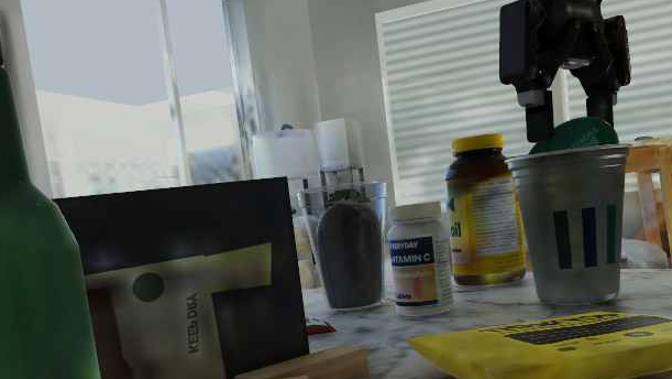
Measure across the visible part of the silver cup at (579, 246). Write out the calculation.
Real size ≈ 12.1 cm
Endpoints: (567, 148), (587, 303)
Apparent size = √((587 - 567)² + (303 - 148)²) = 156 px
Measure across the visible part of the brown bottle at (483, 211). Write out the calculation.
Real size ≈ 14.3 cm
Endpoints: (477, 148), (491, 286)
Apparent size = √((491 - 477)² + (286 - 148)²) = 139 px
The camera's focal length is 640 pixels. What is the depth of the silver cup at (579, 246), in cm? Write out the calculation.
Distance = focal length × real size / apparent size = 640 × 12.1 / 156 = 49.6 cm
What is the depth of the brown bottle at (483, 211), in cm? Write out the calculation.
Distance = focal length × real size / apparent size = 640 × 14.3 / 139 = 65.8 cm
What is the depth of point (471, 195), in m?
0.657
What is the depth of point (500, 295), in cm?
60.3
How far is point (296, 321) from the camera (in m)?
0.381
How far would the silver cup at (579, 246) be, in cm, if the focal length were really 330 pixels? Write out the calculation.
Distance = focal length × real size / apparent size = 330 × 12.1 / 156 = 25.6 cm
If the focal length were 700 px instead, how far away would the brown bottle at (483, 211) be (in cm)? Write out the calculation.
Distance = focal length × real size / apparent size = 700 × 14.3 / 139 = 72.0 cm
